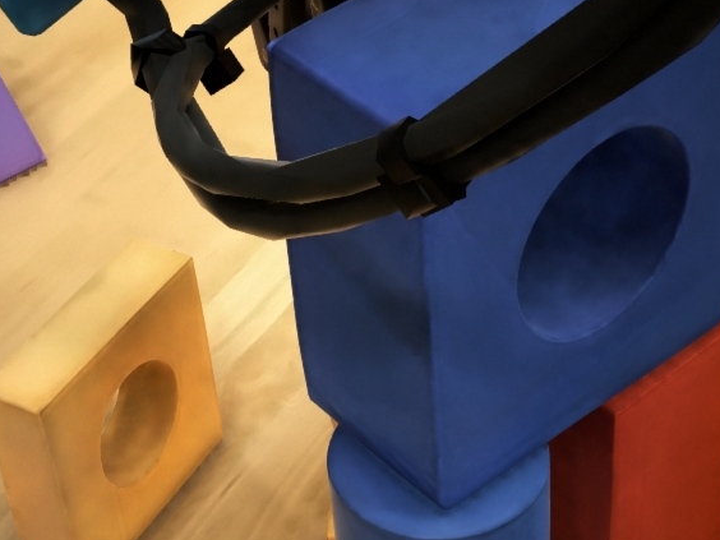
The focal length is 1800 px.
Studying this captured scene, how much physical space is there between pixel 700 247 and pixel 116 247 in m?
0.383

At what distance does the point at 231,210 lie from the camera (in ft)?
0.757

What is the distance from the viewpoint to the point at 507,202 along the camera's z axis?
0.870ft

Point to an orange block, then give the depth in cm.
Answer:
[87, 493], 51.8 cm

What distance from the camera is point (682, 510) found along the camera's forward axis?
0.346 m

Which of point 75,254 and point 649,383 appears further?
point 75,254

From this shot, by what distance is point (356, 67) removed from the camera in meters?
0.261

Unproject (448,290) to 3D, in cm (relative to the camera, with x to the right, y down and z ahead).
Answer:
(1.3, 0.3, 26.6)

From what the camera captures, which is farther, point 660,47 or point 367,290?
point 367,290

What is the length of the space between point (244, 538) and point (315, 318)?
263mm

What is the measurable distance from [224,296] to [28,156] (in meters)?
0.116

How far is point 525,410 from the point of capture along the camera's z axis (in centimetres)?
29.5

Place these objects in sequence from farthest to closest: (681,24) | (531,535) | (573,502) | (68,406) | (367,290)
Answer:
(68,406) → (573,502) → (531,535) → (367,290) → (681,24)

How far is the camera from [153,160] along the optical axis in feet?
2.297

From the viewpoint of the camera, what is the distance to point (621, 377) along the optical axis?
31.1 centimetres

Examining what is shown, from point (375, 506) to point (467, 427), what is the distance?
24mm

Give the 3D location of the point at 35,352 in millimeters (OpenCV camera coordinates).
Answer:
(-91, 23, 505)

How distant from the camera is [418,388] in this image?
0.917ft
